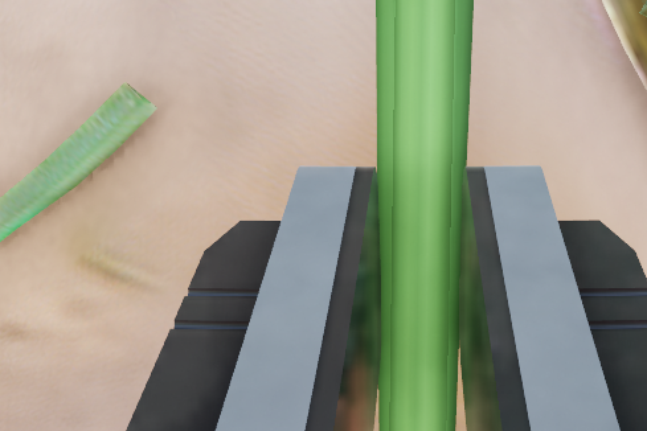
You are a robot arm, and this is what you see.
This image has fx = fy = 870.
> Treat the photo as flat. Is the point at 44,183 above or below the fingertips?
above
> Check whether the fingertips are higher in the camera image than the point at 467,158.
no
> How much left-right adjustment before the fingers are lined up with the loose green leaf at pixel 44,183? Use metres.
0.070 metres left
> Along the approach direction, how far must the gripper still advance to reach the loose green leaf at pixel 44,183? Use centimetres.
roughly 8.0 centimetres
